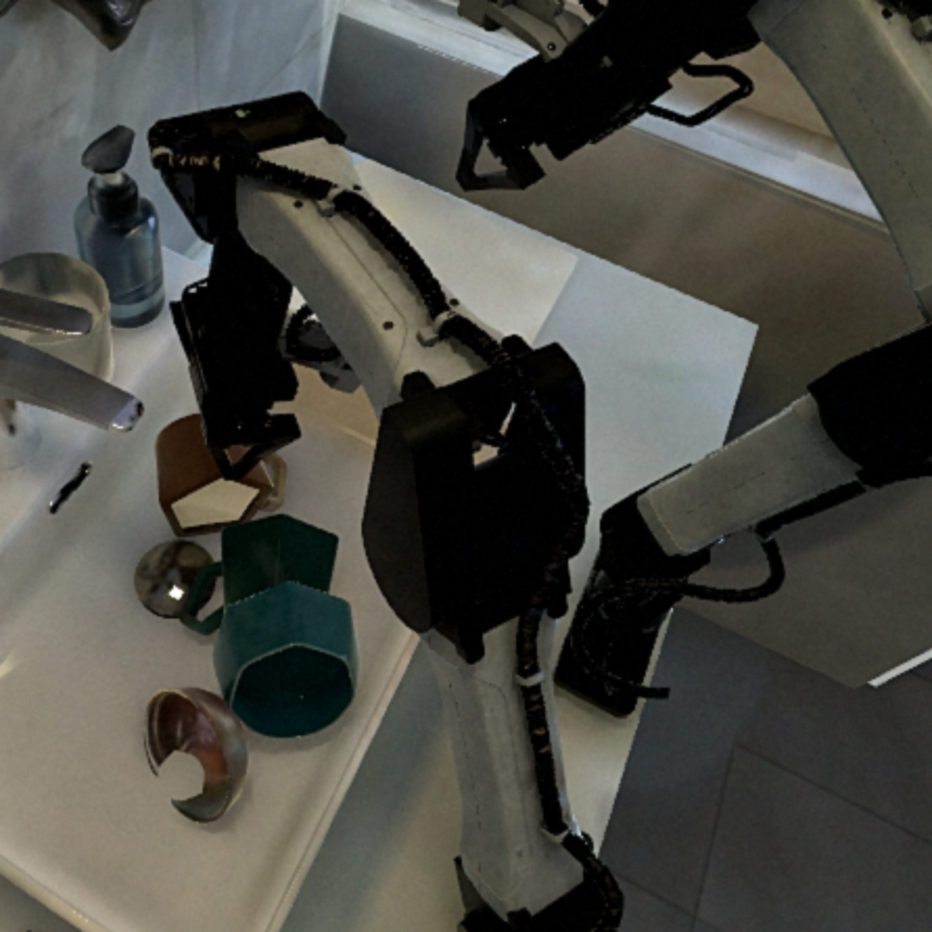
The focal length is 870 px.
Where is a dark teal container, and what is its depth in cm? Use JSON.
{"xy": [301, 676], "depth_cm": 67.3}
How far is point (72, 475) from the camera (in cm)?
68.9
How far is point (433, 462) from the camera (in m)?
0.357
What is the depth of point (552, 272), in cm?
102.5
